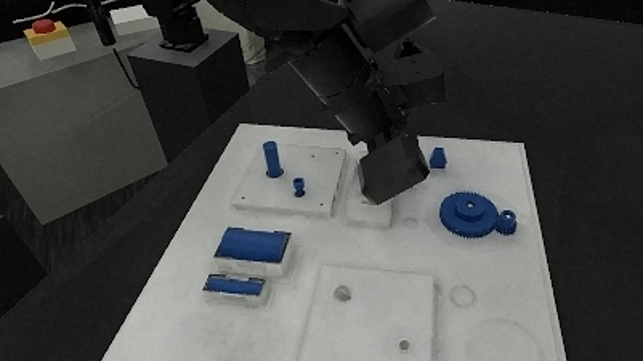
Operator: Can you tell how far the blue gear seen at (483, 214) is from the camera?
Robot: Approximately 478 mm
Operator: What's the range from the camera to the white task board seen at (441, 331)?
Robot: Approximately 404 mm
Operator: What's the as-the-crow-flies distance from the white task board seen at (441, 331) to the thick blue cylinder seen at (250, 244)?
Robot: Approximately 193 mm
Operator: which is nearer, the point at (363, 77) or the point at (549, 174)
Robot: The point at (363, 77)
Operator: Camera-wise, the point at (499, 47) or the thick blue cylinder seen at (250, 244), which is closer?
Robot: The thick blue cylinder seen at (250, 244)
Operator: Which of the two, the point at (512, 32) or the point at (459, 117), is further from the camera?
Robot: The point at (512, 32)
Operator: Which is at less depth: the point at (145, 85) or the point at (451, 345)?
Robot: The point at (451, 345)
